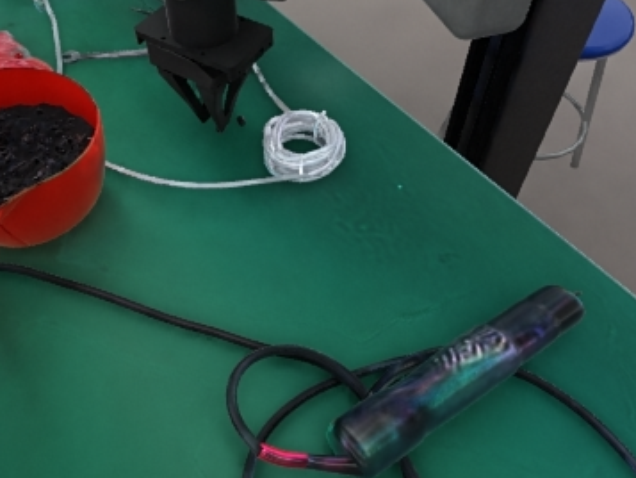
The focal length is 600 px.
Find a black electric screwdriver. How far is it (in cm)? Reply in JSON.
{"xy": [358, 448], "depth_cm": 36.5}
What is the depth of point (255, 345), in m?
0.44
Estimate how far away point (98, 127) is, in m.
0.47
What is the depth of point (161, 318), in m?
0.46
